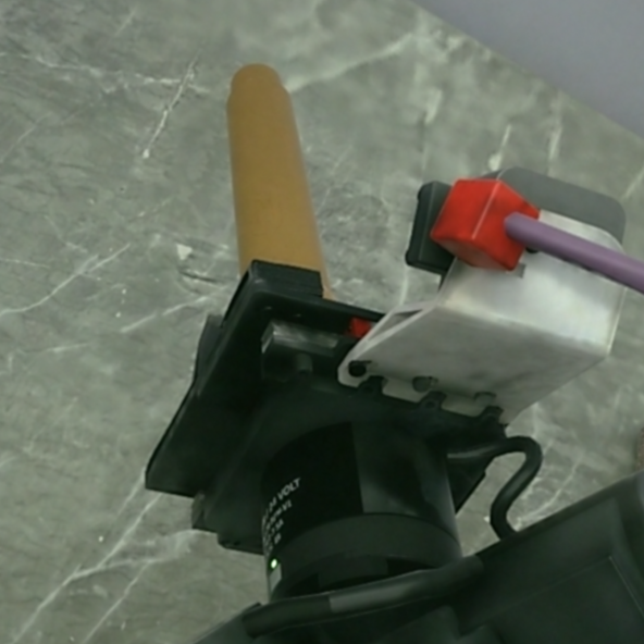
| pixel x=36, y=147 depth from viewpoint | 82.4 centimeters. |
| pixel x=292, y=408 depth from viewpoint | 38.0 centimeters. |
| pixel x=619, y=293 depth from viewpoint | 35.9 centimeters. |
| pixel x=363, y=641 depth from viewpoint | 33.4 centimeters. |
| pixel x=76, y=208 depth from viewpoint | 82.0 centimeters. |
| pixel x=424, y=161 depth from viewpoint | 93.5 centimeters. |
